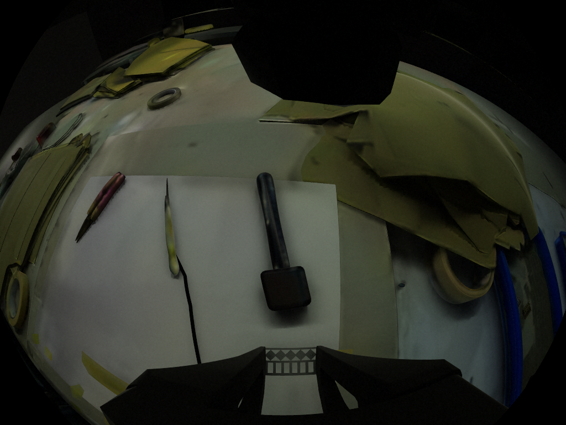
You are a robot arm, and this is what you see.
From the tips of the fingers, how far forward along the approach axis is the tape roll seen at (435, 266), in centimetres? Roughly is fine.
7 centimetres
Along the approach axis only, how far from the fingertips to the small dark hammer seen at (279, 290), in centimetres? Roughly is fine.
3 centimetres
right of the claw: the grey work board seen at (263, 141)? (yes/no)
No
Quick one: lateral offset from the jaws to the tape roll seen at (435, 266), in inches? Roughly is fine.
Right 6 inches
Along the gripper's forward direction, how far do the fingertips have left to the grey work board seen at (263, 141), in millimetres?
121 millimetres
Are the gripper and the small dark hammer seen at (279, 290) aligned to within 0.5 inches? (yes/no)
No
